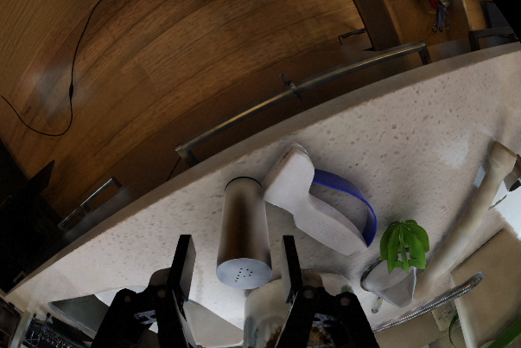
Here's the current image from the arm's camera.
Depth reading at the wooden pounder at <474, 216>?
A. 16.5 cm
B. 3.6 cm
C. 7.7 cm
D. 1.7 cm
A.
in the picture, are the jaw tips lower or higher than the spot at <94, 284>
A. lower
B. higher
B.
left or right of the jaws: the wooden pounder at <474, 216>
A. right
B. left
A.
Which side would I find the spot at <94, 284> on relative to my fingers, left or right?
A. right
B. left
B.
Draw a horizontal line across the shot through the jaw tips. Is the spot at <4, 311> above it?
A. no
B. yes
A.
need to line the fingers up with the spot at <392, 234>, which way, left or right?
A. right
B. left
A.
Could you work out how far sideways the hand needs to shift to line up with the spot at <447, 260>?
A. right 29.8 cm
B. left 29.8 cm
A.
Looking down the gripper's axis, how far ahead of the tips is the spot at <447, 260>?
1.3 cm.
